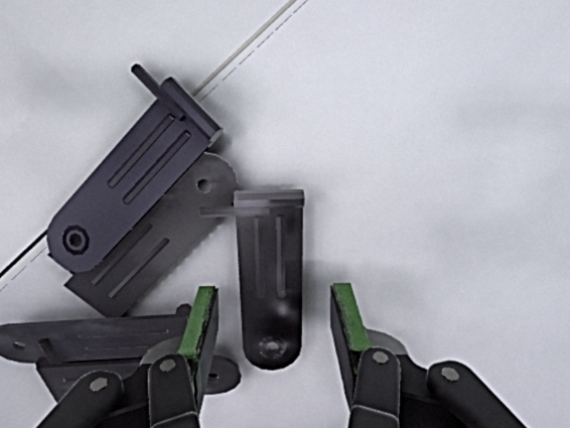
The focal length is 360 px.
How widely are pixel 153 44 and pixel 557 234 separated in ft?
0.676

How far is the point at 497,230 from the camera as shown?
17.6 centimetres

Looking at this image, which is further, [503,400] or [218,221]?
[503,400]

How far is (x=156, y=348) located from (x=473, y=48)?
171 millimetres

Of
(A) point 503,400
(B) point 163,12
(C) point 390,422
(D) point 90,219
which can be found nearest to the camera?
(C) point 390,422

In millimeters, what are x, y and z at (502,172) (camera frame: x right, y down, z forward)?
(100, -20, 166)

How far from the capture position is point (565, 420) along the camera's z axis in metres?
0.217

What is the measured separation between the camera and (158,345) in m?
0.127

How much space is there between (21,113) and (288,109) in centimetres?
11.5

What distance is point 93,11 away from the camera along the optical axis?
136 millimetres

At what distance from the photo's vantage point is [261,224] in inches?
6.26

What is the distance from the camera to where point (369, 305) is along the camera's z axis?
187 mm

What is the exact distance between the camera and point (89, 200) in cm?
15.7

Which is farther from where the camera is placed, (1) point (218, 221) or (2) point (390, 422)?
(1) point (218, 221)

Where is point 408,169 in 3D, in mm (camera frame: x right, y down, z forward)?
(56, -21, 163)

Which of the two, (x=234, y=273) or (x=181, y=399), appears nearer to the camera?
(x=181, y=399)

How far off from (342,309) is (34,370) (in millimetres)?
169

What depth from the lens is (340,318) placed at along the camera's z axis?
135 mm

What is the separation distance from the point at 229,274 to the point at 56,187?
0.089 meters

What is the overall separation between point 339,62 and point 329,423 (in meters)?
0.192

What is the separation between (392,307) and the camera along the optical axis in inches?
7.39

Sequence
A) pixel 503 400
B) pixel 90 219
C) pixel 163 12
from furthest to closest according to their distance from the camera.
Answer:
1. pixel 503 400
2. pixel 90 219
3. pixel 163 12

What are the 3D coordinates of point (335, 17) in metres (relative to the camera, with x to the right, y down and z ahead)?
(0.021, -0.081, 0.140)
